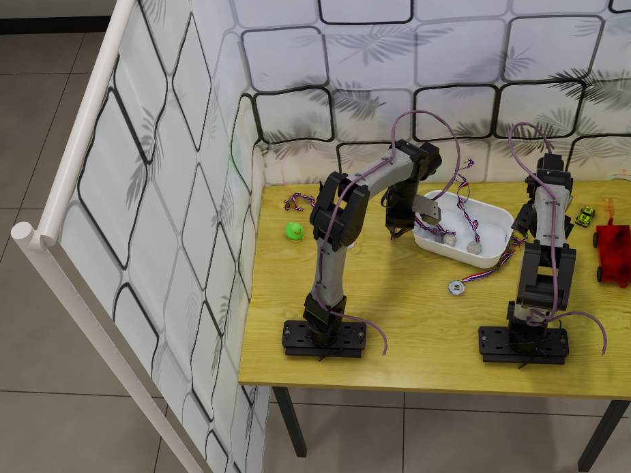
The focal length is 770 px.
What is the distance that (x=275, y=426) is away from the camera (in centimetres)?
253.5

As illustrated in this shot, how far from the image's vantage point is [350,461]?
244.3 cm

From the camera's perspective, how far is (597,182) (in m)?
2.043

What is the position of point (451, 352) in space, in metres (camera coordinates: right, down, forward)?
(0.319, 0.272, 1.809)

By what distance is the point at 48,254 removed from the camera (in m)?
0.901

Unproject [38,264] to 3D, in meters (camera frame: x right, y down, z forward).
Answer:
(-0.325, 0.033, 0.897)

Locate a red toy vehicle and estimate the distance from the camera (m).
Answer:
[610,255], 1.871 m

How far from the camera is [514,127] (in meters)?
1.607

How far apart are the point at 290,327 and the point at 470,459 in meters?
0.916

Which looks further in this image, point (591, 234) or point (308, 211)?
point (308, 211)

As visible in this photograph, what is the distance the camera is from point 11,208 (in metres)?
3.185

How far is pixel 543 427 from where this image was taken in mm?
2444

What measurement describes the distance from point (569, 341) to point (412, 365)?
37.0cm

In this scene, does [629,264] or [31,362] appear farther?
[31,362]

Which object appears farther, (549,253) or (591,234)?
(591,234)

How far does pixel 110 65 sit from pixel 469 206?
118.3cm

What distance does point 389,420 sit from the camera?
8.224 feet

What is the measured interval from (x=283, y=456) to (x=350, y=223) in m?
1.217
